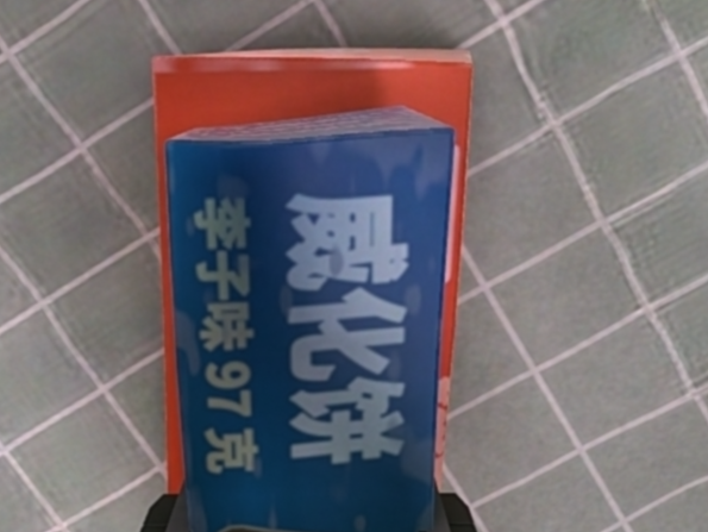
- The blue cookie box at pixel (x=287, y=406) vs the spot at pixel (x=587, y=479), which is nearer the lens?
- The blue cookie box at pixel (x=287, y=406), it seems.
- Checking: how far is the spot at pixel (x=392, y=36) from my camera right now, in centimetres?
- Depth: 20.9 centimeters.
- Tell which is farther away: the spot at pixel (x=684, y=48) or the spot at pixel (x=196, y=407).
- the spot at pixel (x=684, y=48)
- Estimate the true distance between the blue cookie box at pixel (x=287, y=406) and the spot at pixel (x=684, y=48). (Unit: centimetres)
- Best guess: 18.0 centimeters.
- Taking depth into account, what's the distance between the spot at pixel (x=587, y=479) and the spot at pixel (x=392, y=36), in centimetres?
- Looks like 18.2 centimeters.
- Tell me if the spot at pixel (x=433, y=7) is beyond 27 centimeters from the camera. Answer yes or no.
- No.
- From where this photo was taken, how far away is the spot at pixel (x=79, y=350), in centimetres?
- I'd say 23.6 centimeters.
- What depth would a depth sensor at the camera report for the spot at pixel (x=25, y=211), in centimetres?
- I'd say 22.0 centimeters.
